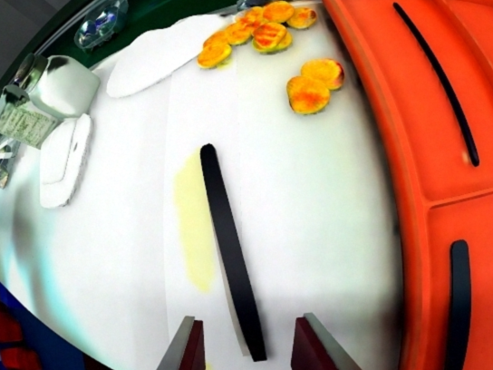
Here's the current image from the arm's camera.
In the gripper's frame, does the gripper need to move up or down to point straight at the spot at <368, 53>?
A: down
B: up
B
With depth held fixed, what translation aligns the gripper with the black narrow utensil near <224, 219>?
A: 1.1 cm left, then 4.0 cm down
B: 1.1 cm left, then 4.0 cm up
B
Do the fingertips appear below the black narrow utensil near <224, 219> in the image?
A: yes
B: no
A
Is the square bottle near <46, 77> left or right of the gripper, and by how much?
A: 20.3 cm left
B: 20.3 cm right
A
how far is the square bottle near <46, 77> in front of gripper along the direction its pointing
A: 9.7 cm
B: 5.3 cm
A
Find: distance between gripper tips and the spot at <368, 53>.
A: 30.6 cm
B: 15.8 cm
B
